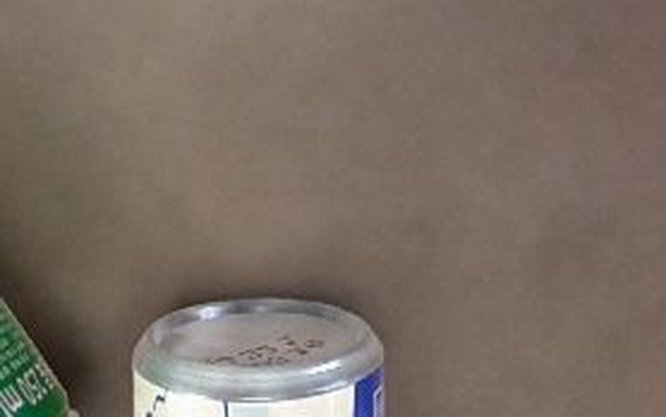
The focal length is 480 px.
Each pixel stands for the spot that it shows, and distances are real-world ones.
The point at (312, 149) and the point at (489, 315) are 6.6 cm apart.
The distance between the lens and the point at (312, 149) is 12.8 cm.
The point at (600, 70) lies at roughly 13.8 cm from the camera.
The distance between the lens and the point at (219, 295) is 12.7 cm.
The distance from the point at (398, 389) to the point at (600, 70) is 10.1 cm.
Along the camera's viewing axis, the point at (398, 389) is 13.6 cm out.
